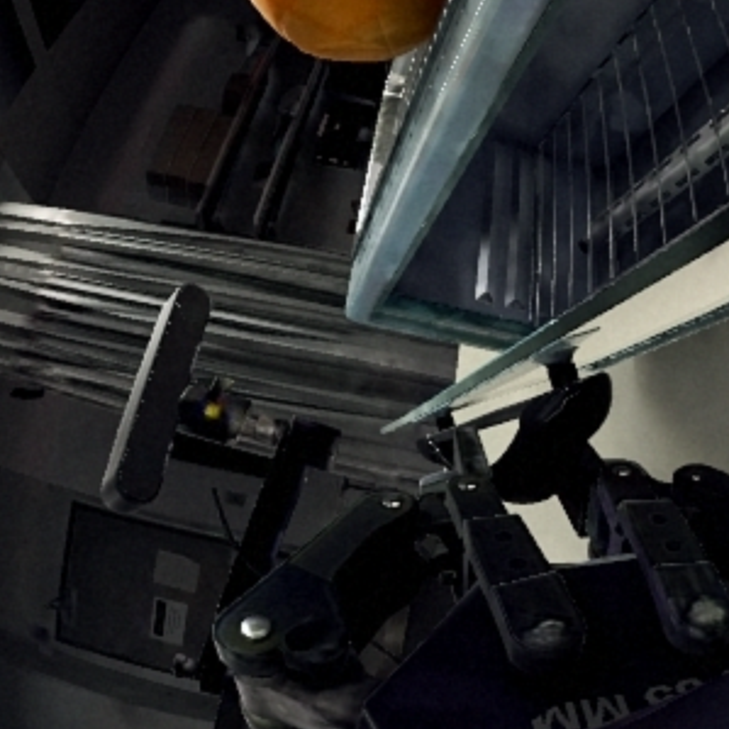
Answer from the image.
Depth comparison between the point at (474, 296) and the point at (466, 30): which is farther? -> the point at (474, 296)
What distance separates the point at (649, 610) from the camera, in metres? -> 0.07m
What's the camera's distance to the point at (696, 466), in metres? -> 0.11m
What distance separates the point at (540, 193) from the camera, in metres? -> 0.33m
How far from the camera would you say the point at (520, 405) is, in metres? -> 0.13m
